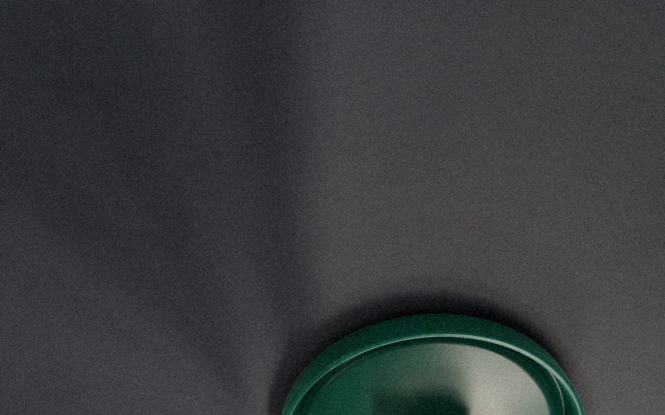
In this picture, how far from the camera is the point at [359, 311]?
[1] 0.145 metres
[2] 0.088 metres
[1]
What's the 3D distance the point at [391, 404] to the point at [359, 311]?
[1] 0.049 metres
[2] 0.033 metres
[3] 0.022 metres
[2]
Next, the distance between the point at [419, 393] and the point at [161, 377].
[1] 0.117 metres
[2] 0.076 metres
[2]
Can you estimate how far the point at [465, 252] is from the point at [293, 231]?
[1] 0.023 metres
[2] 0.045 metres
[2]
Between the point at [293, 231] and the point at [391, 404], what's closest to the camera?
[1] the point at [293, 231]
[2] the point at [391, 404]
[1]
